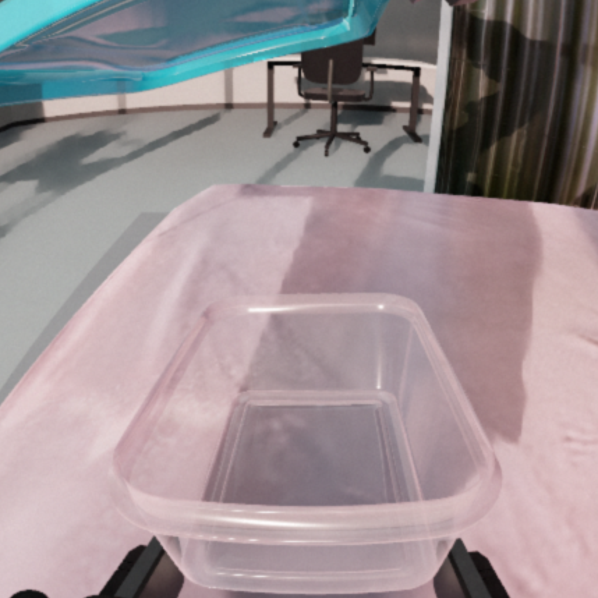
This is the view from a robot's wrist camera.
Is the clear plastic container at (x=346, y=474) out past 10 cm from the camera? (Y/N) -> Y.
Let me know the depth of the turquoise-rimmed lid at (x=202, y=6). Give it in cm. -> Its depth is about 9.0 cm.
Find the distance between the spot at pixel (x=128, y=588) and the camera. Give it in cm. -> That's 9.1 cm.
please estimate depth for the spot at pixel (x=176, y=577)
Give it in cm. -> Its depth is about 11.7 cm.
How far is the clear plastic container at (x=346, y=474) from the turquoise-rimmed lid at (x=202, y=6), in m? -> Straight line: 0.169 m.
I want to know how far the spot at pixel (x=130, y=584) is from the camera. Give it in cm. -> It's 9.3 cm away.
